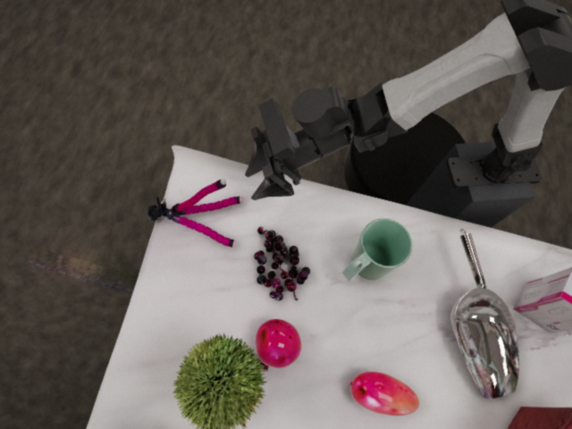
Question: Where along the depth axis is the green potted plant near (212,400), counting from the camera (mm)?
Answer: 480

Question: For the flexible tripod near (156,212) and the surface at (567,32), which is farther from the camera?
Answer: flexible tripod near (156,212)

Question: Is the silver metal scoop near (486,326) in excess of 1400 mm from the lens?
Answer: no

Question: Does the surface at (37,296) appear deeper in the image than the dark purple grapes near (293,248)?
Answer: yes

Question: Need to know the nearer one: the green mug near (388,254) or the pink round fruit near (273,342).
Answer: pink round fruit

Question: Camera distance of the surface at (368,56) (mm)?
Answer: 1954

